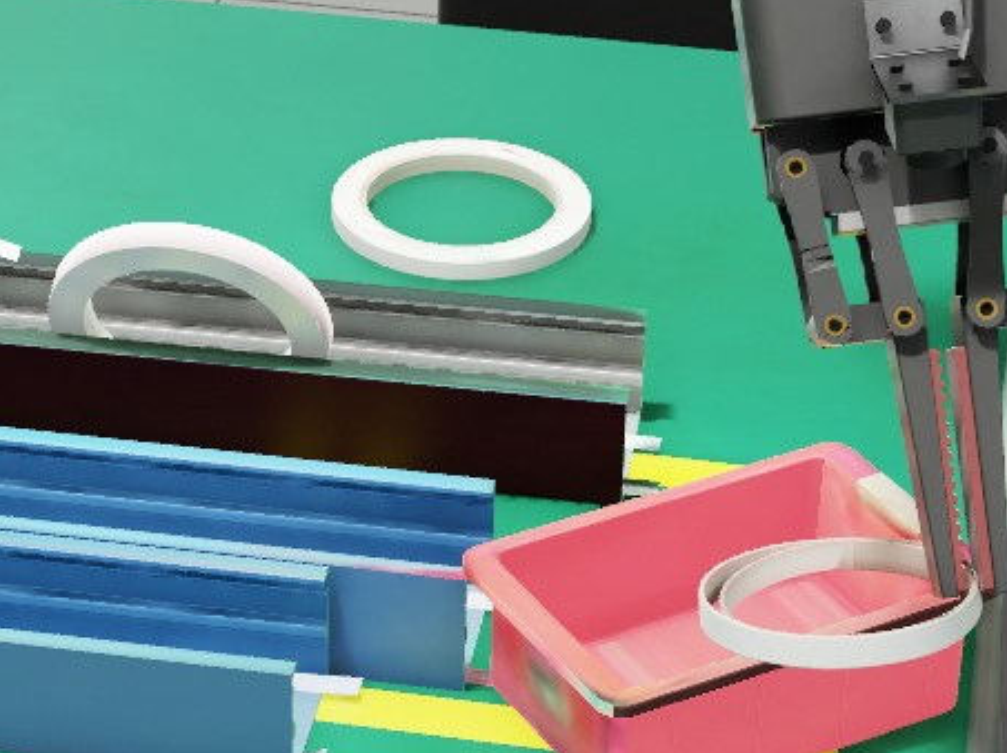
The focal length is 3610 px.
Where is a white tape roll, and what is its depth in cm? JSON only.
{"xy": [354, 214], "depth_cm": 144.6}
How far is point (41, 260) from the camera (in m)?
1.338
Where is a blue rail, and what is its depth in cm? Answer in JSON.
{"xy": [138, 647], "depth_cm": 113.0}
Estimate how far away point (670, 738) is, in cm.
111.8
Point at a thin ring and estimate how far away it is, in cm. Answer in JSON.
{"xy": [912, 563], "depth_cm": 105.9}
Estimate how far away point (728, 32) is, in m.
1.751
